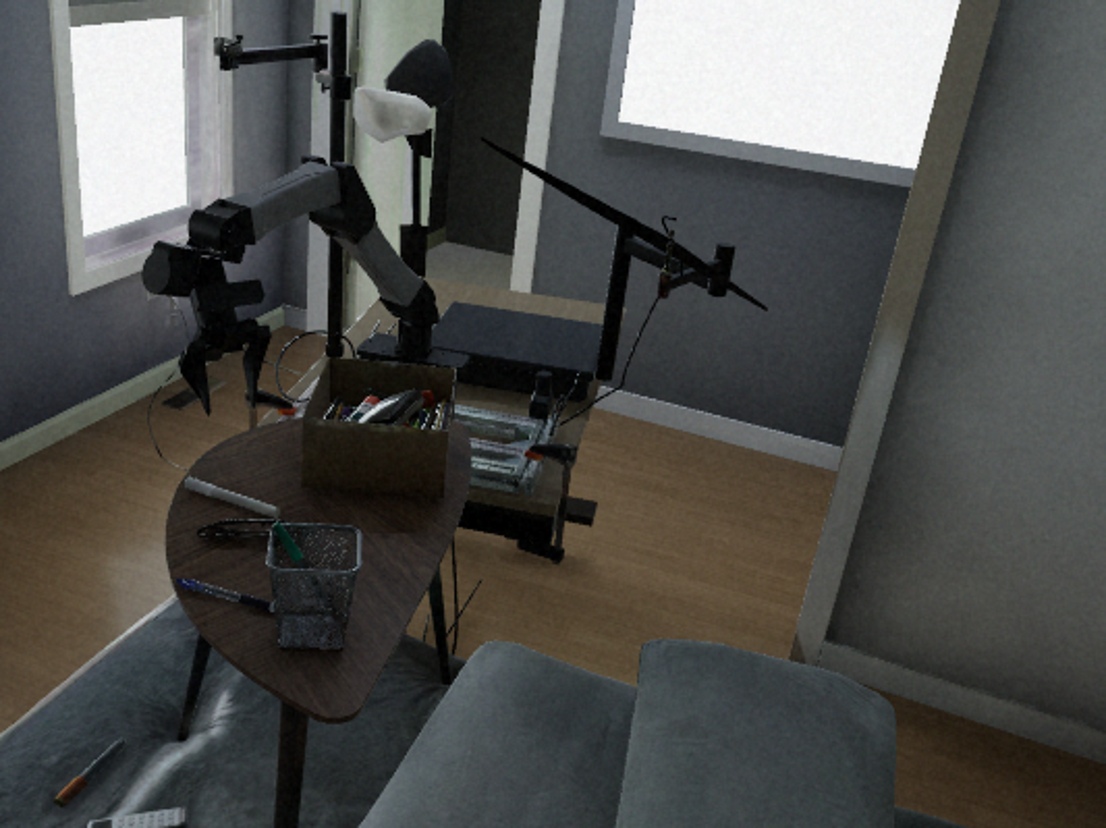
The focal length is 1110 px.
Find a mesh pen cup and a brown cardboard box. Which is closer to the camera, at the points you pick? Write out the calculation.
Mesh pen cup: at (320, 633), depth ≈ 118.6 cm
Brown cardboard box: at (357, 459), depth ≈ 151.8 cm
Compare the depths: 118.6 < 151.8
Closer to the camera: mesh pen cup
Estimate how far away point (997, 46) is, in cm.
218.7
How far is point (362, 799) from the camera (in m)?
1.661
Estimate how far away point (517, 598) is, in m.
3.018
